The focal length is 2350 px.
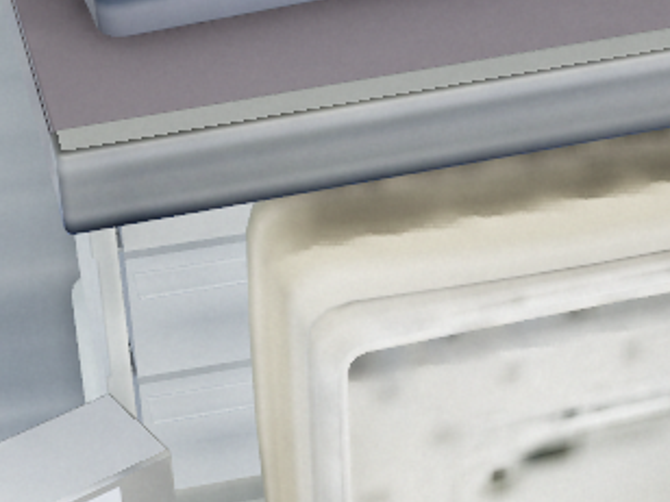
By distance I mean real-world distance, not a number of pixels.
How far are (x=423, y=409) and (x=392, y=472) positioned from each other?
2.9cm

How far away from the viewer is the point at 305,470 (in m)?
0.78

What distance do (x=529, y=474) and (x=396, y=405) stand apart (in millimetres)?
67

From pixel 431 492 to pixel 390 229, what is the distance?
140 mm

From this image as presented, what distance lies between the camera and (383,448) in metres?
0.84

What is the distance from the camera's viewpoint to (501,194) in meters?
0.78

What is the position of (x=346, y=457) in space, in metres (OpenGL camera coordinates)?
(0.004, -0.064, -0.736)

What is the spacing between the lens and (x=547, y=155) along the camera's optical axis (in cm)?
79.1

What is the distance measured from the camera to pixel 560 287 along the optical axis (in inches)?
28.58

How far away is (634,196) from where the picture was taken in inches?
30.60

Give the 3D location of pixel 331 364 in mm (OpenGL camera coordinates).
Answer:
(-1, -34, -715)

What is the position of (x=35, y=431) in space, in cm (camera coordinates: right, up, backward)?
(-9.8, -6.0, -78.7)

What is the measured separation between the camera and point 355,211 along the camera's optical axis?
766mm

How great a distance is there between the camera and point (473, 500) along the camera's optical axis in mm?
869

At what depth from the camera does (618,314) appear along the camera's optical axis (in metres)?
0.84
